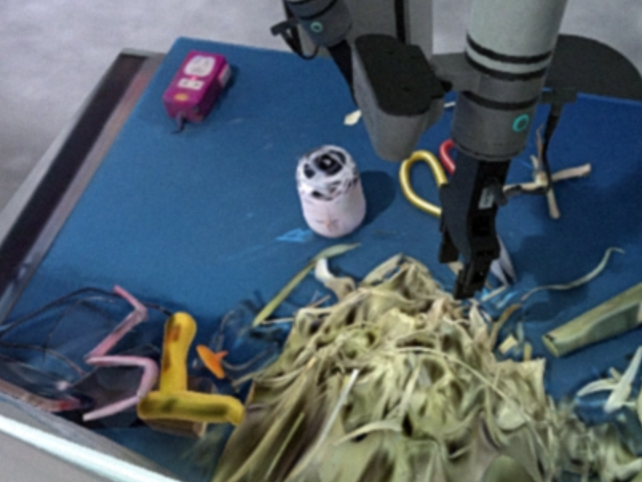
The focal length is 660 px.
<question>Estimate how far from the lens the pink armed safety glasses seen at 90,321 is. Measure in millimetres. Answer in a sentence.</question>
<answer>The pink armed safety glasses seen at 90,321 sits 726 millimeters from the camera.</answer>
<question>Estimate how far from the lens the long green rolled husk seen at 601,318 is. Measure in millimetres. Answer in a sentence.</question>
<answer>The long green rolled husk seen at 601,318 sits 652 millimeters from the camera.</answer>
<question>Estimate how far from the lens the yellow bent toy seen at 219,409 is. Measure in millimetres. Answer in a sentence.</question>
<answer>The yellow bent toy seen at 219,409 sits 629 millimeters from the camera.</answer>
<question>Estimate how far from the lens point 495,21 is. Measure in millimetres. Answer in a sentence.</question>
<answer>Point 495,21 sits 403 millimeters from the camera.</answer>
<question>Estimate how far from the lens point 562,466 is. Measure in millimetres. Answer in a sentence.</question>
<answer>Point 562,466 sits 600 millimeters from the camera.</answer>
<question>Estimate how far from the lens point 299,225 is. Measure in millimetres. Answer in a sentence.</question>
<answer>Point 299,225 sits 801 millimeters from the camera.</answer>
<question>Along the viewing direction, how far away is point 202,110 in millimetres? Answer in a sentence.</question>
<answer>Point 202,110 sits 904 millimeters from the camera.</answer>
